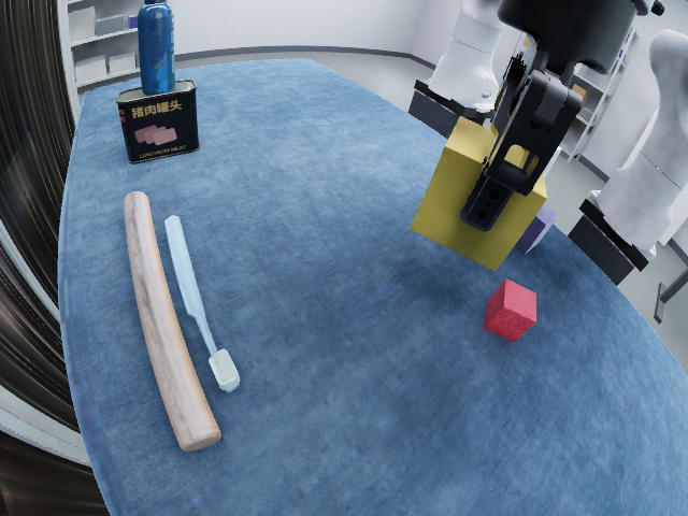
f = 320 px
> distance camera the red cube located at (517,310)
Measure in mm. Format: JSON
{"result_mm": 239}
> The black tin can located at (172,135) nearer to the lens than the wooden rod located at (159,324)? Format: JSON
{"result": false}
> What distance separates point (156,9) from the camera in mm? Format: JSON
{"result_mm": 216}
> What's the range from the camera to the white toothbrush located at (174,233) in mm? Format: JSON
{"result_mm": 263}
> Quick one: depth of the blue spray bottle located at (162,58) in mm? Format: JSON
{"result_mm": 260}
> Could you estimate how far point (497,187) is from the camera in mm? Format: JSON
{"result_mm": 162}
> How far does the wooden rod located at (159,324) sit from point (156,9) in mm? Format: JSON
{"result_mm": 300}
